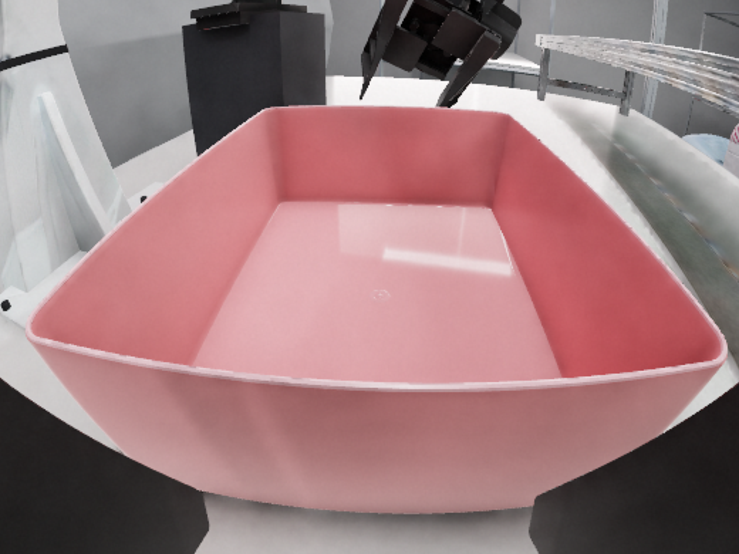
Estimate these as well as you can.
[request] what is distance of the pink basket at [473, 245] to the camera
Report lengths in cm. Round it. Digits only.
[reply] 33
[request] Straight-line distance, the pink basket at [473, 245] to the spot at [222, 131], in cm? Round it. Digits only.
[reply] 34
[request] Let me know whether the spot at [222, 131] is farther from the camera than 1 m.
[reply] no
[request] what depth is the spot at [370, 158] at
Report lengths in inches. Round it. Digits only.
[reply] 15
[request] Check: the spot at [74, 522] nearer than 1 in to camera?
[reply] no
